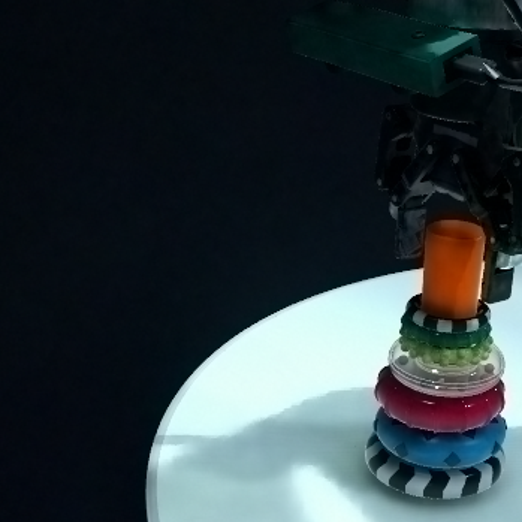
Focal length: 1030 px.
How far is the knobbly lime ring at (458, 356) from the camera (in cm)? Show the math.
True size: about 6.3 cm
Opposite edges: (401, 346), (490, 352)
Apparent size = sqrt((490 - 401)^2 + (352 - 346)^2) = 89 px
Distance = focal length * true size / apparent size = 1030 * 6.3 / 89 = 72.9 cm
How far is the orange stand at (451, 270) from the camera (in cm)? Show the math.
True size: about 6.8 cm
Opposite edges: (446, 318), (457, 220)
Apparent size = sqrt((457 - 446)^2 + (318 - 220)^2) = 99 px
Distance = focal length * true size / apparent size = 1030 * 6.8 / 99 = 70.7 cm
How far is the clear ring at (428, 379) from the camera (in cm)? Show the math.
True size: about 8.1 cm
Opposite edges: (388, 365), (503, 371)
Apparent size = sqrt((503 - 388)^2 + (371 - 365)^2) = 115 px
Distance = focal length * true size / apparent size = 1030 * 8.1 / 115 = 72.5 cm
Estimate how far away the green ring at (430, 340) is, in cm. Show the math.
True size: about 6.1 cm
Opposite edges: (401, 326), (487, 338)
Apparent size = sqrt((487 - 401)^2 + (338 - 326)^2) = 87 px
Distance = focal length * true size / apparent size = 1030 * 6.1 / 87 = 72.2 cm
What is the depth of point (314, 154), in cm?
179.6
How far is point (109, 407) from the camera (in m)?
2.10
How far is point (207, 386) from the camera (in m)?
0.88
